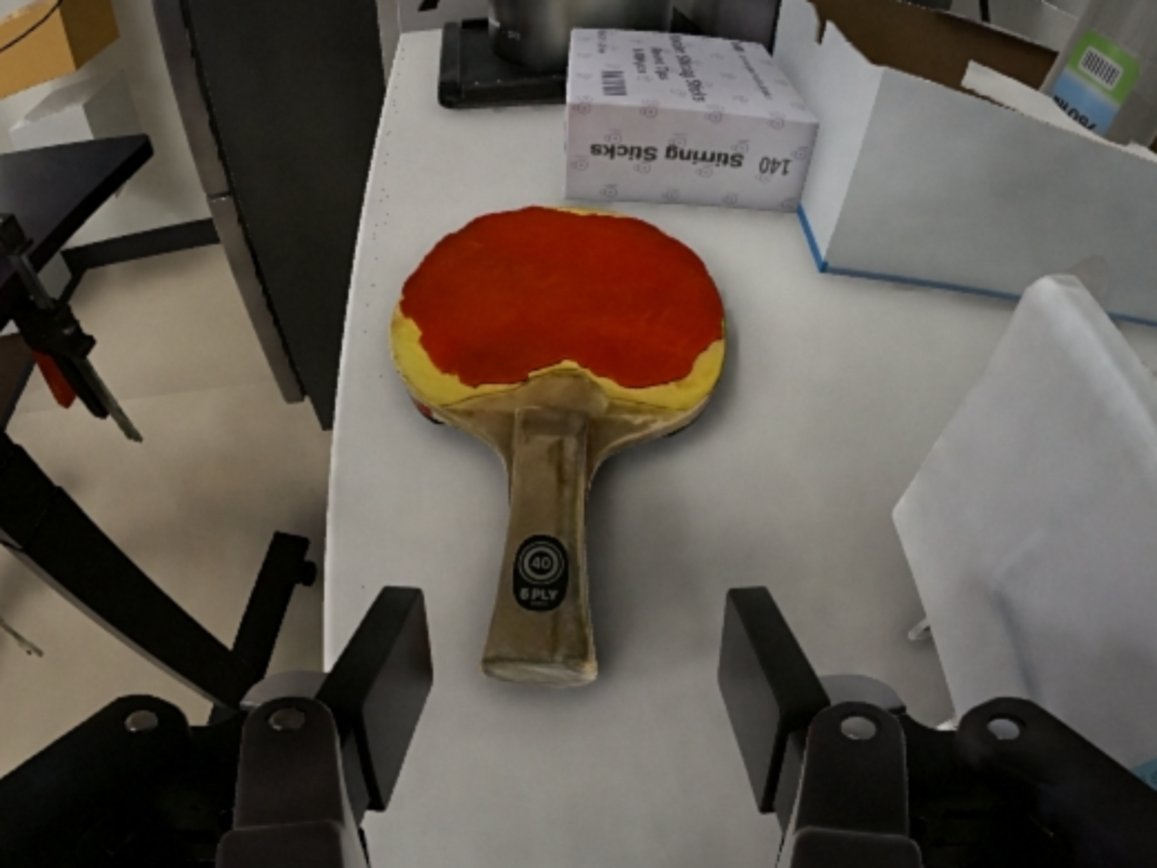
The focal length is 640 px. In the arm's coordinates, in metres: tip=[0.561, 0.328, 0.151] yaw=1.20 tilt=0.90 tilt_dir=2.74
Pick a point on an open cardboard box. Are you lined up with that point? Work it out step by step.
Open cardboard box: at (995, 203)
Going straight down, the gripper lands at: (567, 722)
Error right in the image ≈ 0.214 m
Error up in the image ≈ 0.210 m
Image right, in the arm's axes = (cos(yaw), sin(yaw)) = (cos(1.20), sin(1.20)) = (0.362, 0.932)
Image up, in the arm's axes = (-sin(yaw), cos(yaw)) = (-0.932, 0.362)
Move = error right × image right + error up × image up = 0.214 × (0.362, 0.932) + 0.210 × (-0.932, 0.362) = (-0.118, 0.275) m
Goal = tip + move = (0.561, 0.328) + (-0.118, 0.275) = (0.443, 0.603) m
Distance to move = √((-0.118)² + 0.275²) = 0.299 m
Lined up (within 0.02 m)? 0.299 ≥ 0.02, so no
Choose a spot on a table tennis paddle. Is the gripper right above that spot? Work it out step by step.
Table tennis paddle: at (602, 340)
Going straight down, the gripper lands at: (567, 722)
Error right in the image ≈ 0.012 m
Error up in the image ≈ 0.151 m
Image right, in the arm's axes = (cos(yaw), sin(yaw)) = (cos(1.20), sin(1.20)) = (0.362, 0.932)
Image up, in the arm's axes = (-sin(yaw), cos(yaw)) = (-0.932, 0.362)
Move = error right × image right + error up × image up = 0.012 × (0.362, 0.932) + 0.151 × (-0.932, 0.362) = (-0.136, 0.066) m
Goal = tip + move = (0.561, 0.328) + (-0.136, 0.066) = (0.425, 0.394) m
Distance to move = √((-0.136)² + 0.066²) = 0.151 m
Lined up (within 0.02 m)? 0.151 ≥ 0.02, so no
